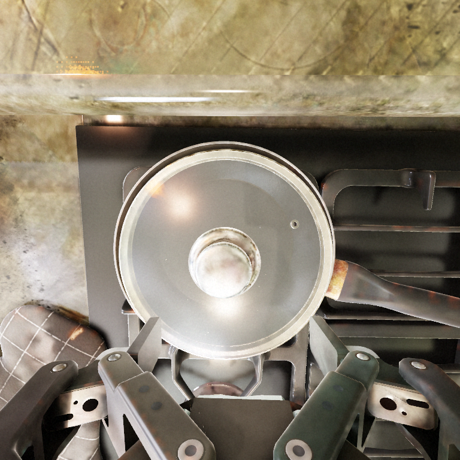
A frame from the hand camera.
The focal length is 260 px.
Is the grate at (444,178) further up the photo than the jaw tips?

Yes.

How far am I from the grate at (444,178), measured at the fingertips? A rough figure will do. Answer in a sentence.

The separation between the fingertips and the grate at (444,178) measures 0.30 m.

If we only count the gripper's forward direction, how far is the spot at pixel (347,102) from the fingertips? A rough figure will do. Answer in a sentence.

Projected onto the approach axis, the distance from the fingertips to the spot at pixel (347,102) comes to 0.01 m.

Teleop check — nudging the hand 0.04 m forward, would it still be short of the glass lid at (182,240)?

Yes.

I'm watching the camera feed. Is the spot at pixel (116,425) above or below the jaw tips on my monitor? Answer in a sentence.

The spot at pixel (116,425) appears below the jaw tips in the frame.

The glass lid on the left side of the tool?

Yes.

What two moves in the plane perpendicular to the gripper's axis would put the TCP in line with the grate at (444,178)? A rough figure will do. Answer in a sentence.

In the gripper frame, pointing the fingers straight at the grate at (444,178) calls for a shift of 0.24 m right and 0.10 m up.

